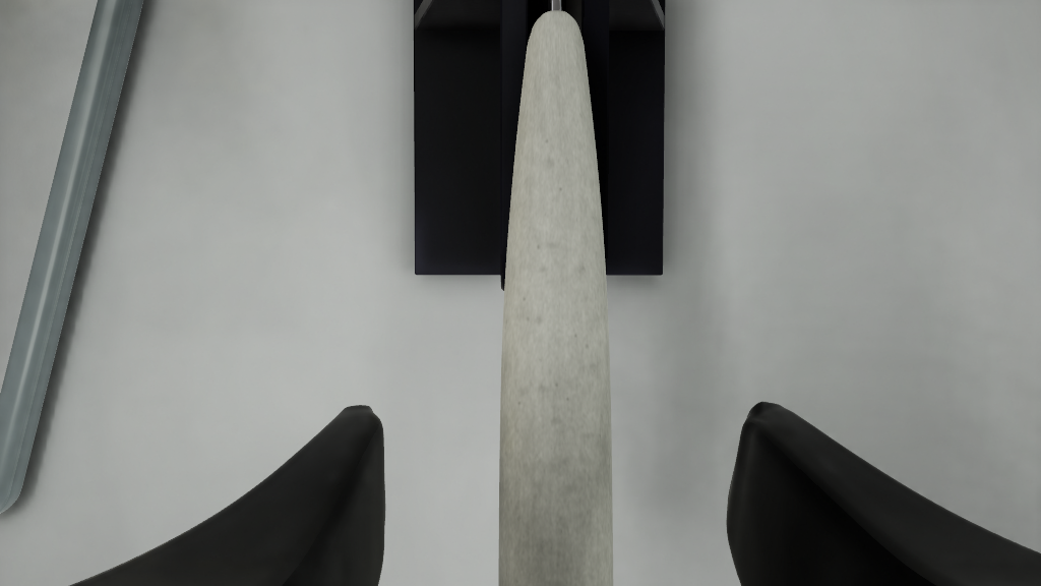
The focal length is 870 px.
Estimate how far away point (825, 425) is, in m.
0.286
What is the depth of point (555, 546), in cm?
13.4
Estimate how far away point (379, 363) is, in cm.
28.5
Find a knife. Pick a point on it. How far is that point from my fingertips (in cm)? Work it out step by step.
Where the fingertips would meet: at (569, 472), depth ≈ 12.9 cm
Knife: at (556, 280), depth ≈ 13.7 cm
Ahead = object depth − fingertip depth = 13.7 − 12.9 = 0.8 cm
Right of the fingertips ≈ -0.2 cm
Down from the fingertips ≈ -2.8 cm
Distance = √(ahead² + right² + down²) = √(0.8² + (-0.2)² + (-2.8)²) = 2.9 cm
